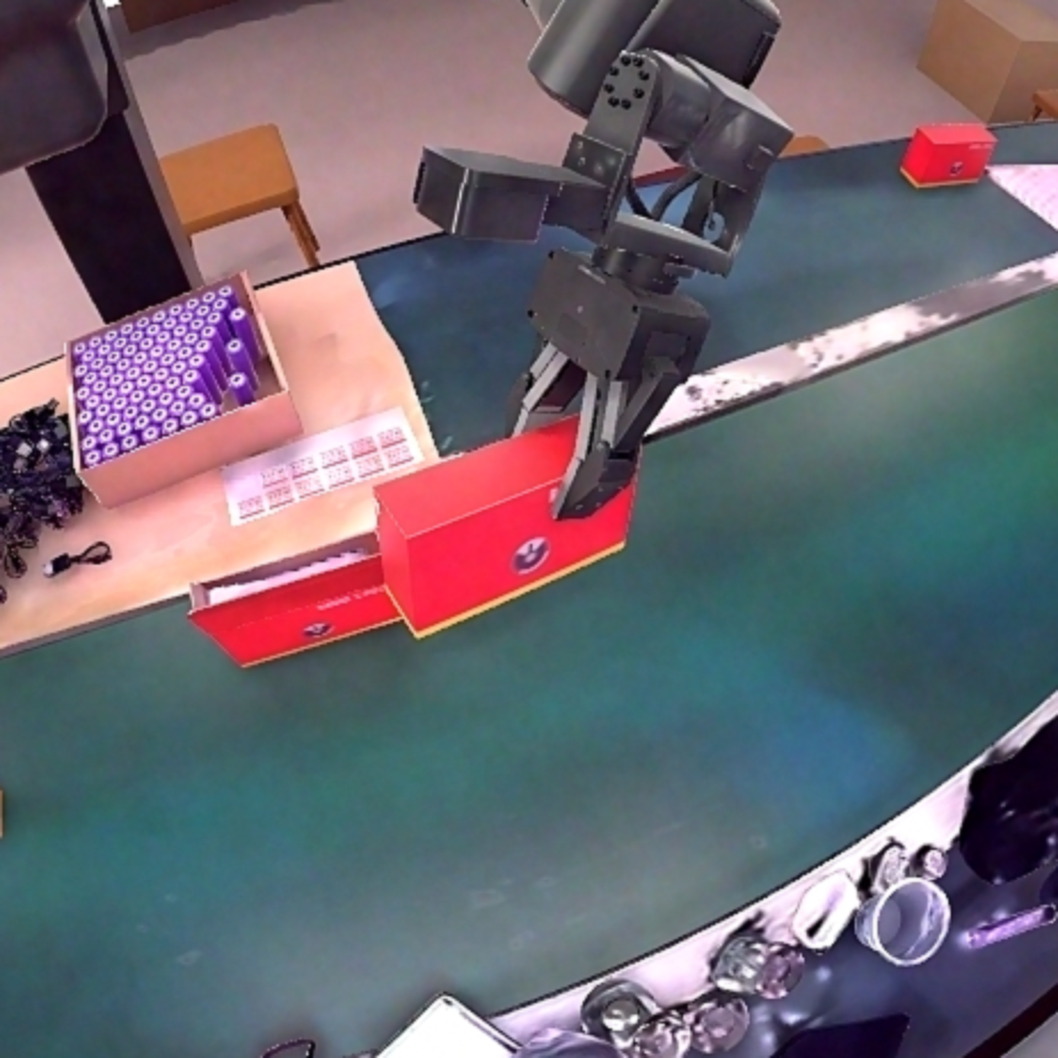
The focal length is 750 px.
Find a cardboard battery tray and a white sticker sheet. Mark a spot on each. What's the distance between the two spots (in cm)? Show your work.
Cardboard battery tray: pixel (284, 423), depth: about 68.6 cm
White sticker sheet: pixel (353, 460), depth: about 68.8 cm
Offset in the image plane: about 7.3 cm
Depth offset = 68.8 - 68.6 = 0.2 cm
Distance = sqrt(offset in the image plane^2 + depth offset^2) = sqrt(7.3^2 + 0.2^2) = 7.3 cm
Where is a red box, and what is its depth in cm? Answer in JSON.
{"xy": [501, 538], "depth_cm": 39.8}
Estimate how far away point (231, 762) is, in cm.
54.0
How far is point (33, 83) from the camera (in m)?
0.554
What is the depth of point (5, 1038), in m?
0.391
